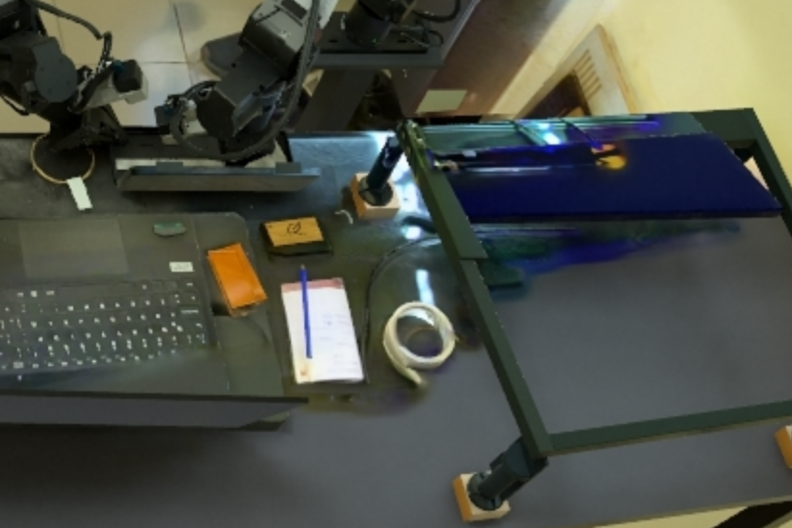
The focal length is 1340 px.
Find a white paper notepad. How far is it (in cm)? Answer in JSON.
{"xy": [343, 361], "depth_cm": 168.0}
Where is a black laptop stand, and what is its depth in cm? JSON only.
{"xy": [247, 353], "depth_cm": 162.4}
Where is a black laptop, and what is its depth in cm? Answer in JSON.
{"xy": [97, 340], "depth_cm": 156.6}
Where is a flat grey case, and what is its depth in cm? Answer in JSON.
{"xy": [268, 180], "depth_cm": 170.4}
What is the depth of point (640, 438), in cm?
153.8
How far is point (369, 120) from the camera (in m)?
2.82
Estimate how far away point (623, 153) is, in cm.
173.3
